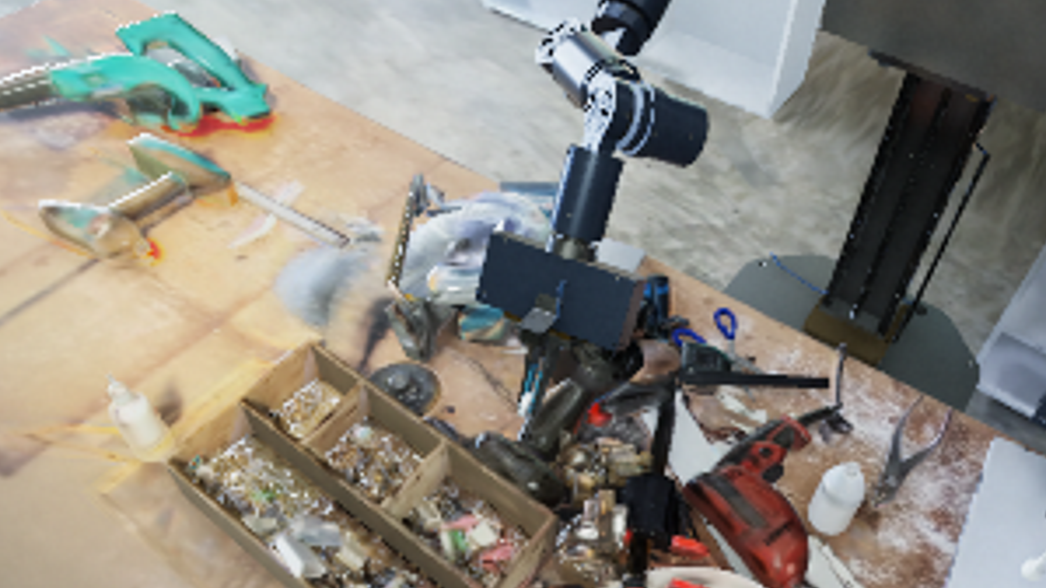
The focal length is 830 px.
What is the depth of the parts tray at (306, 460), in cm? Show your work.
Real size ≈ 22.1 cm
Edges: (287, 587), (432, 423)
Apparent size = √((432 − 287)² + (587 − 423)²) = 219 px
Depth = focal length × real size / apparent size = 830 × 22.1 / 219 = 83.8 cm
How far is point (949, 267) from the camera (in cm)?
247.8
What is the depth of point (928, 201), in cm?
144.8
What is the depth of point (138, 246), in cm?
115.0
